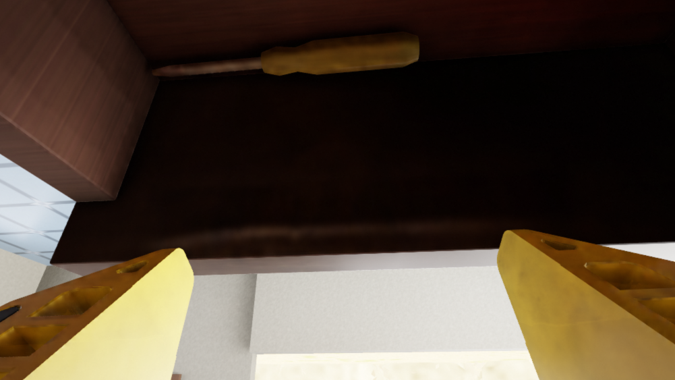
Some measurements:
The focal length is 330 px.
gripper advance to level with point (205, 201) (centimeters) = 5.3
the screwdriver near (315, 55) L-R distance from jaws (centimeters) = 1.0 to the left
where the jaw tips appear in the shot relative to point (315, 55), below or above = below
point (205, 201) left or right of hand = left
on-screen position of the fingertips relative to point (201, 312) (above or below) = above
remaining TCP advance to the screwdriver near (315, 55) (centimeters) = 10.6
